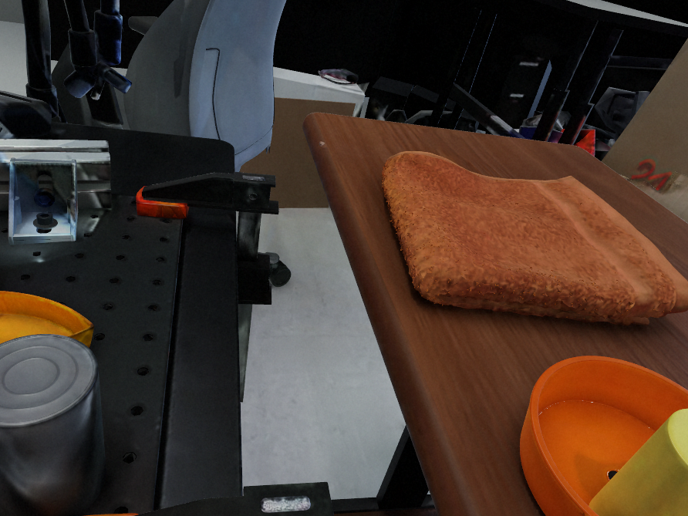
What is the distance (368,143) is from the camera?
512mm

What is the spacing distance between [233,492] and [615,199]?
0.454m

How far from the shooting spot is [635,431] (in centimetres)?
24.6

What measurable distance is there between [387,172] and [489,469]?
0.248 metres

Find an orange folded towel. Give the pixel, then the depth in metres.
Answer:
[556,254], 0.349 metres

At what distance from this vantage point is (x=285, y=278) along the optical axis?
151.9cm

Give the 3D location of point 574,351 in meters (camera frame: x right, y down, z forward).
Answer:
(0.130, 0.052, 0.303)

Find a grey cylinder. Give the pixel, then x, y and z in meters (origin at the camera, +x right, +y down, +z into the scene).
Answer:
[14, 405], at (-0.108, 0.048, 0.170)

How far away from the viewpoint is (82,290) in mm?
311

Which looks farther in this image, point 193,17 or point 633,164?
point 193,17

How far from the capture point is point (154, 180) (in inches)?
18.10

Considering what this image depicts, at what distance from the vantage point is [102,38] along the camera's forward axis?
529mm

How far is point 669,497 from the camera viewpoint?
0.172 m

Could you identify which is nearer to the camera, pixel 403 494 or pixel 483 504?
pixel 483 504

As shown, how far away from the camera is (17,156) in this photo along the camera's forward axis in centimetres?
34.6

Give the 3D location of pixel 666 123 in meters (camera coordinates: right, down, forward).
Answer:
(0.351, -0.146, 0.582)

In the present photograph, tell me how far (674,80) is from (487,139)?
0.207 metres

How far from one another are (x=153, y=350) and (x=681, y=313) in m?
0.340

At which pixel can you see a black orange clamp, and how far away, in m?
(251, 201), 0.403 m
